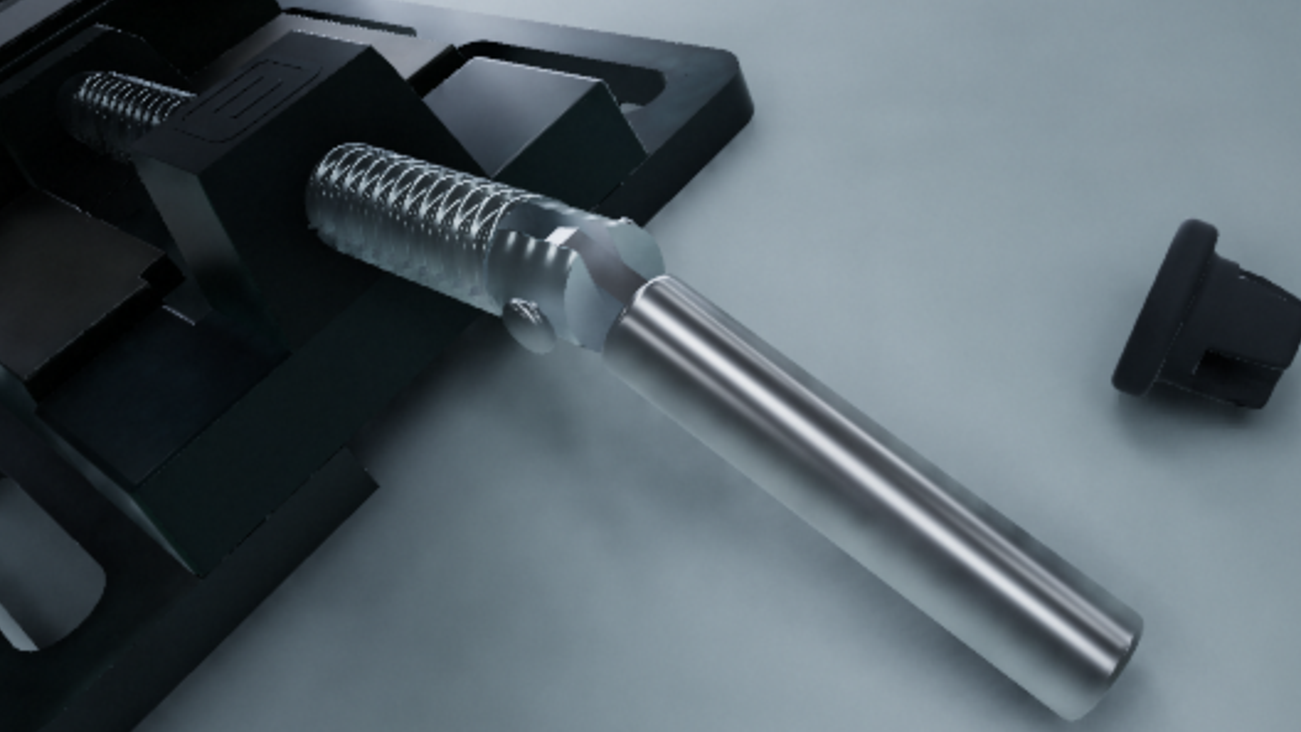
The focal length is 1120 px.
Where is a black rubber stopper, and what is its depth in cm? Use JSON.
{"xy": [1208, 329], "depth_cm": 10.7}
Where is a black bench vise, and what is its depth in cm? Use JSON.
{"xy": [378, 232], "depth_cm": 11.8}
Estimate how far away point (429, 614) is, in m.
0.128
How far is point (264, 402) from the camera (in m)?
0.131
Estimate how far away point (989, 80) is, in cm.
17.0
